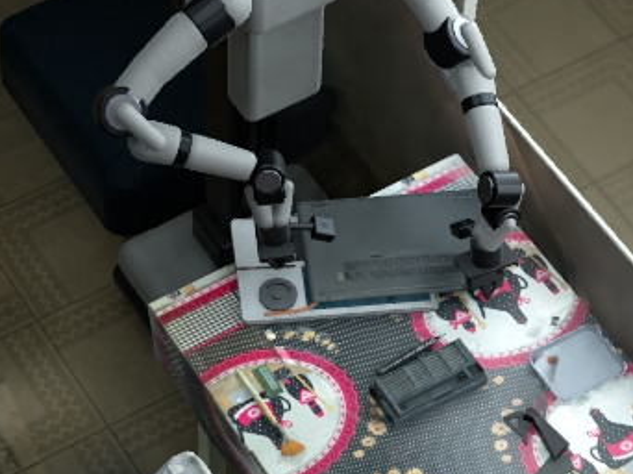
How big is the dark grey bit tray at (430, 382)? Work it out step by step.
Physical size ~ 18.5 cm
Edges: (385, 401), (473, 356)
Size in the image = sqrt((473 - 385)**2 + (401 - 356)**2) = 99 px
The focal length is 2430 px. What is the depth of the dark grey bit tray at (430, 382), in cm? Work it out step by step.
Distance = focal length * physical size / size in the image = 2430 * 18.5 / 99 = 454.1 cm
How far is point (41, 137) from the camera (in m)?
5.634
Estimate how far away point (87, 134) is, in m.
5.400
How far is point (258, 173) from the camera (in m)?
4.242
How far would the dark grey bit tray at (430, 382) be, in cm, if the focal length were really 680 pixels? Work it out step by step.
Distance = focal length * physical size / size in the image = 680 * 18.5 / 99 = 127.1 cm
